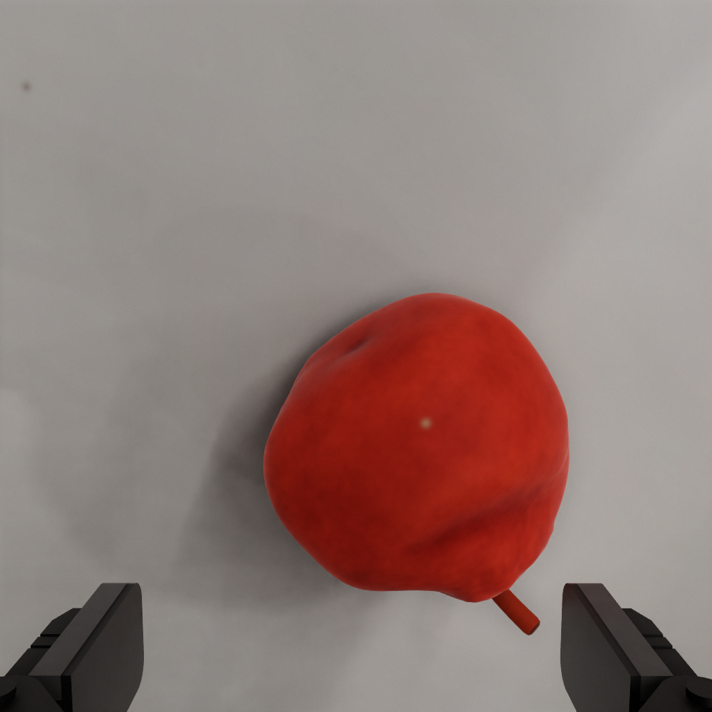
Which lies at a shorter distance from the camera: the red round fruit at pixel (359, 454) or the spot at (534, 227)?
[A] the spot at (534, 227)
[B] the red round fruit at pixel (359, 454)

[B] the red round fruit at pixel (359, 454)

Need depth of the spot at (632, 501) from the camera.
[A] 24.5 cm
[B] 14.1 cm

[A] 24.5 cm

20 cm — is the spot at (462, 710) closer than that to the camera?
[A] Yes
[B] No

[B] No

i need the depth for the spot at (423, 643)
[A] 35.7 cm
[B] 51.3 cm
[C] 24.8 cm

[C] 24.8 cm

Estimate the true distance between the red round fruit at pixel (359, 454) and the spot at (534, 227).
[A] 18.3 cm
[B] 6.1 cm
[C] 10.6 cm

[C] 10.6 cm

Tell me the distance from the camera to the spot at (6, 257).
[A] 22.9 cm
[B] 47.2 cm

[A] 22.9 cm

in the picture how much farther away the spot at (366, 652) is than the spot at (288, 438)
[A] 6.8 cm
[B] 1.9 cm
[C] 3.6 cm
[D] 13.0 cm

[A] 6.8 cm

